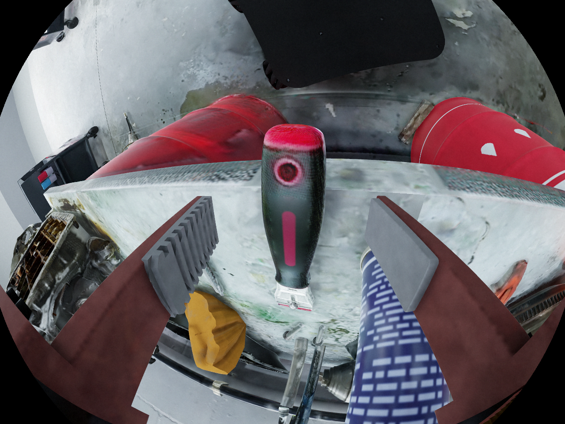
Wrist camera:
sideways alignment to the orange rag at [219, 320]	Left: 0.084 metres
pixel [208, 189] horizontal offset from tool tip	Left: 0.055 metres
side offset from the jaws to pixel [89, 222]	Left: 0.389 metres
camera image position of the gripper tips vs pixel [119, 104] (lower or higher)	Lower
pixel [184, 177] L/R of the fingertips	Left
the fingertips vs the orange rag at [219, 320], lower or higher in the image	Higher
